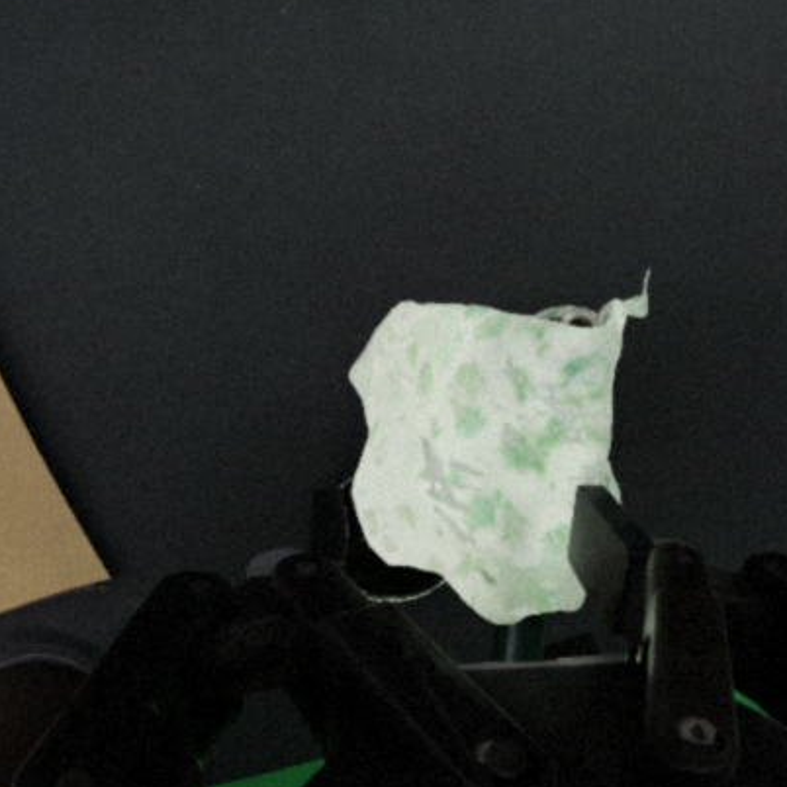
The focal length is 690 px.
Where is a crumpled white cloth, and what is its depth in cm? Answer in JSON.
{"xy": [498, 527], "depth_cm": 23.1}
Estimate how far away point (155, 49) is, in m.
0.32
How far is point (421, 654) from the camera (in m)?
0.09
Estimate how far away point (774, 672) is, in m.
0.12
